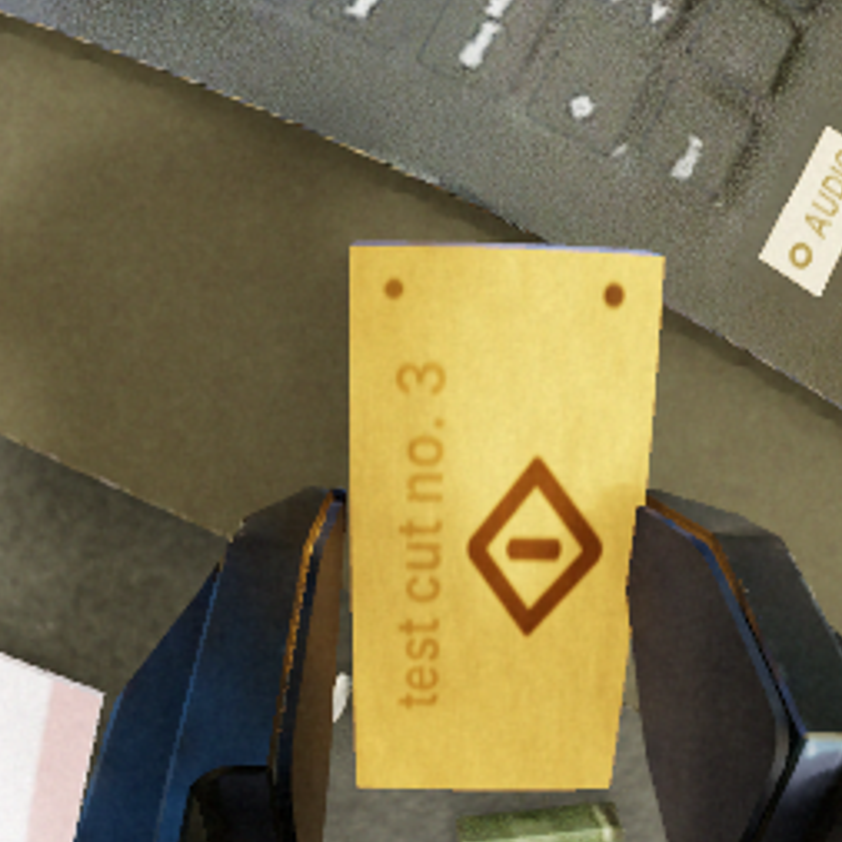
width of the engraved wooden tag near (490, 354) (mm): 32
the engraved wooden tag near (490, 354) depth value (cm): 9.5
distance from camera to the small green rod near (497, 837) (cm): 19.5
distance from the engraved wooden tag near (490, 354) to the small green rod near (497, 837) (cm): 13.3
